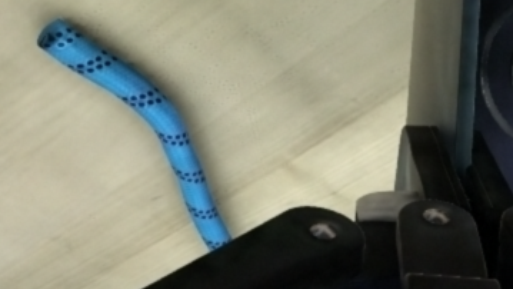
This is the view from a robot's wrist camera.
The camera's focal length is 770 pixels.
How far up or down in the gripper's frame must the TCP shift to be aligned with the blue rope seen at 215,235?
Down by 130 mm
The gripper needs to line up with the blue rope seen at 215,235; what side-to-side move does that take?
Left by 75 mm
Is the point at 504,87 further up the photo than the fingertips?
Yes
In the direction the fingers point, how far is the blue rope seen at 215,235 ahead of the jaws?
184 mm
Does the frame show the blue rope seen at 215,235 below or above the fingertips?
Below
